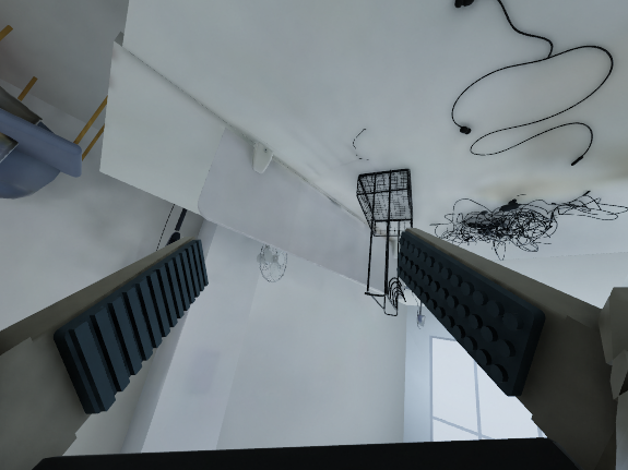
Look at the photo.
When the fan located at (279,261) and the black earphone cable located at (464,131) are compared by camera distance, the farther is the fan.
When the white desk divider panel located at (293,207) and pixel (181,345) are compared by camera distance, the farther is pixel (181,345).
When pixel (193,24) and pixel (596,181) are compared by camera distance, the farther is pixel (596,181).
When pixel (229,275) and pixel (502,157) are compared by camera distance, the farther is pixel (229,275).
When pixel (198,0) and pixel (575,257) are compared by camera distance, the farther is pixel (575,257).
A string stretched from the white desk divider panel located at (293,207) to pixel (198,0) would measure 38.1 cm.
